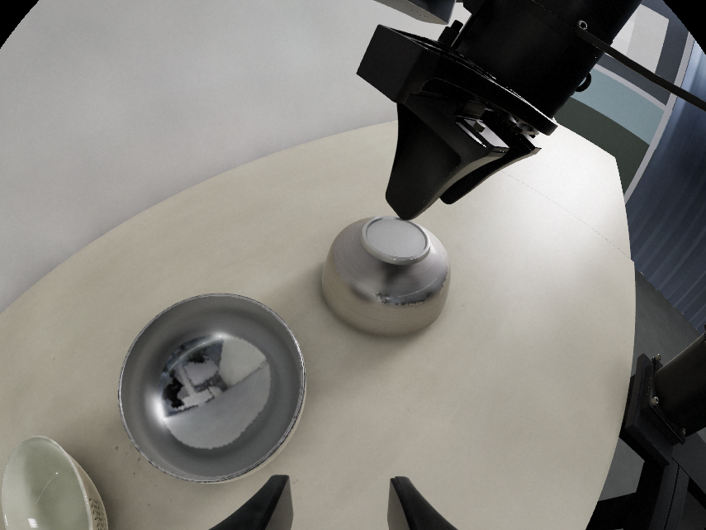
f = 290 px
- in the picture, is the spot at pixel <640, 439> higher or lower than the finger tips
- Higher
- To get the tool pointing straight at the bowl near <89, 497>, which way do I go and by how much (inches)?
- Left 7.1 inches / down 2.8 inches
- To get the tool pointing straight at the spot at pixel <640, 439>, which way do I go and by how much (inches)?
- Right 12.5 inches / down 3.5 inches
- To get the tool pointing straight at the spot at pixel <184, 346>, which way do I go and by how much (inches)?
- Left 5.3 inches / up 1.0 inches
